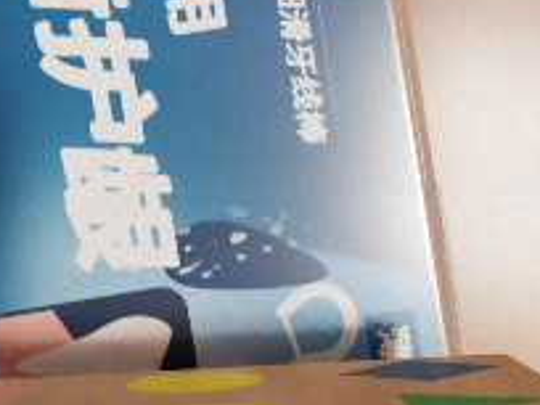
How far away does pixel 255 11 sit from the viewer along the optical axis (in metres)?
0.168

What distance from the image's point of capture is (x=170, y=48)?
0.168 m

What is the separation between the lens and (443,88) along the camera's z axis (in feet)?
0.658

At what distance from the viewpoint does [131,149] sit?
0.550 ft

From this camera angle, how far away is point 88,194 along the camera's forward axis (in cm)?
16.8

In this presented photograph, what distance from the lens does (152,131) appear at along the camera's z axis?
16.8 centimetres

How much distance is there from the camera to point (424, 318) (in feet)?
0.557

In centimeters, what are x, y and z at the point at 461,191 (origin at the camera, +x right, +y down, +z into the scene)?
(2.3, -0.1, 20.1)

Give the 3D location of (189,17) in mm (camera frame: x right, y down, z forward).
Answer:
(-8, -19, 168)

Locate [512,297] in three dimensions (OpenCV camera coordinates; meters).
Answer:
(0.030, 0.012, 0.202)

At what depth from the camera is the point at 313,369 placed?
137 millimetres

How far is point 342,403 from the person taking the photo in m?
0.118
